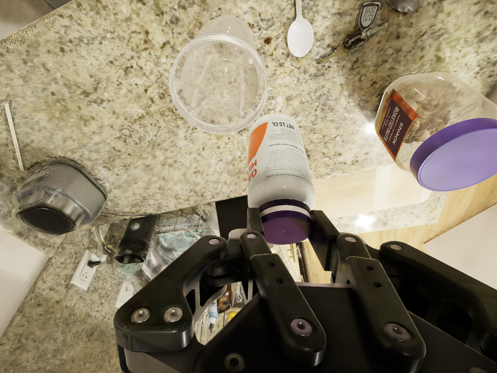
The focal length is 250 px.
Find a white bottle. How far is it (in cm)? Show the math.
Position in the image: (268, 147)
Edges: (247, 164), (308, 165)
Apparent span = sqrt((308 - 247)^2 + (165 - 164)^2) = 61 px
Real span: about 4.6 cm
Depth = focal length * real span / apparent span = 250 * 4.6 / 61 = 18.9 cm
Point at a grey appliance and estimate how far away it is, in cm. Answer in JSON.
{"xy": [47, 209], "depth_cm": 54.2}
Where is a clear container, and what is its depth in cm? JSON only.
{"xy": [238, 81], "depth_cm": 37.2}
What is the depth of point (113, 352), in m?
0.849
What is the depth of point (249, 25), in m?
0.379
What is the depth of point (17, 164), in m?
0.617
